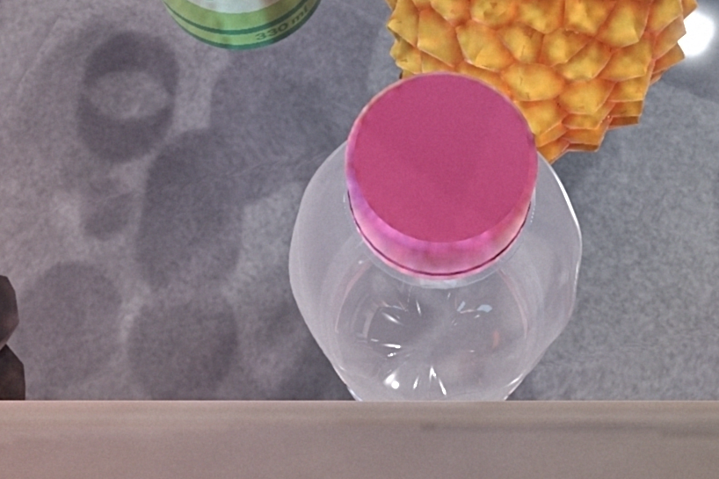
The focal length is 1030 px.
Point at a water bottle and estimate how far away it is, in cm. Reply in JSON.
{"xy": [487, 262], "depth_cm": 16.9}
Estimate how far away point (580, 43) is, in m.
0.283
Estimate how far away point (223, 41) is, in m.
0.390
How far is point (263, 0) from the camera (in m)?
0.363
